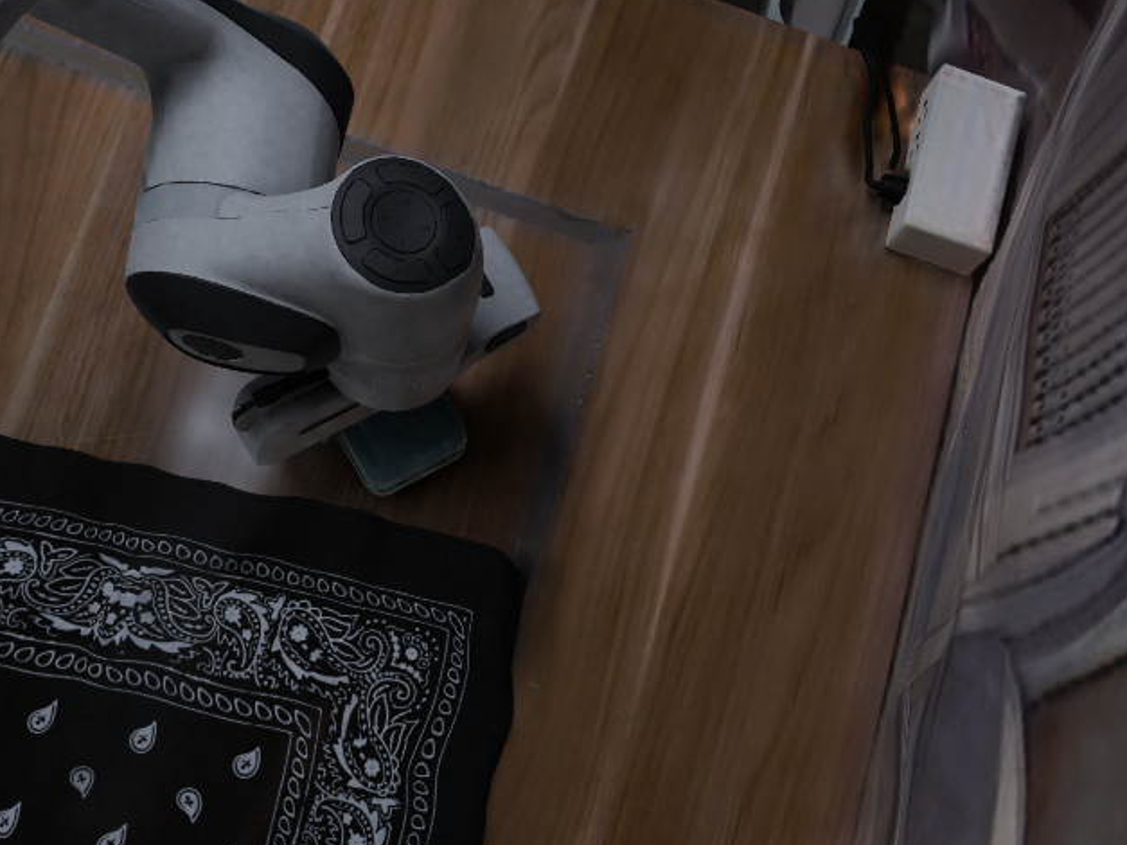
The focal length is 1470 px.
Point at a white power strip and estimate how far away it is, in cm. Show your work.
Location: (949, 229)
Edge pixels: (896, 251), (937, 72)
Size in the image = sqrt((937 - 896)^2 + (251 - 72)^2) = 184 px
True size ≈ 14.2 cm
Depth = focal length * true size / size in the image = 1470 * 14.2 / 184 = 113.4 cm
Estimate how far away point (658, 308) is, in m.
1.072
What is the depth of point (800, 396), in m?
1.077
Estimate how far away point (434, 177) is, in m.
0.719
